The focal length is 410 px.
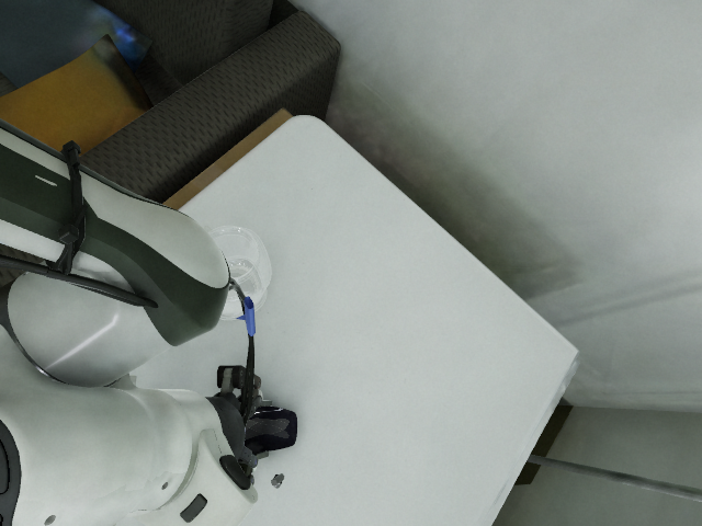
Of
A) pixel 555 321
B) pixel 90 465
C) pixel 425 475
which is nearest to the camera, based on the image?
pixel 90 465

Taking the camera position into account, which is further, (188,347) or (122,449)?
(188,347)

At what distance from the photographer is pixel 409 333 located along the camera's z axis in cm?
61.1

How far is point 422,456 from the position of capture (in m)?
0.564

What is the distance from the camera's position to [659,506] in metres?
0.812

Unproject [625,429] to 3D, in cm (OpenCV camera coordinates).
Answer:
(67.9, 41.1, 102.1)

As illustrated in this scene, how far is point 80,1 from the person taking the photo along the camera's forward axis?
81.4 cm

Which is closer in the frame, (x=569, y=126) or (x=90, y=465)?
(x=90, y=465)

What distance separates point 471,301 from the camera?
25.57 inches

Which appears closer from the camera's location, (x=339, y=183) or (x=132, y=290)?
(x=132, y=290)

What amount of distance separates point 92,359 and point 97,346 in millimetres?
11

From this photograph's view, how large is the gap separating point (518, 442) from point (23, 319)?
1.996ft

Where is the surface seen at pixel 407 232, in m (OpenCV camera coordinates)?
(0.090, -0.048, 0.659)

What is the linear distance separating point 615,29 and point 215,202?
1.856 ft

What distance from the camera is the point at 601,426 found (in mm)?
1090

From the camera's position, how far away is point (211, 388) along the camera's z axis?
528 millimetres

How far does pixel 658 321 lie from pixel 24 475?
37.36 inches

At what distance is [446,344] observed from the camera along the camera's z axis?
61.9 cm

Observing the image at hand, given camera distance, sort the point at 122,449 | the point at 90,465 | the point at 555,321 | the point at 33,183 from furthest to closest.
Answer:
the point at 555,321
the point at 122,449
the point at 90,465
the point at 33,183

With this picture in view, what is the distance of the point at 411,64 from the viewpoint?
0.745 m

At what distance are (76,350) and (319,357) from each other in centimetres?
35.2

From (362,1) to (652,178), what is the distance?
548 millimetres

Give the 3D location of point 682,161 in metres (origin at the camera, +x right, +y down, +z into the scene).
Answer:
(0.451, -0.138, 0.561)
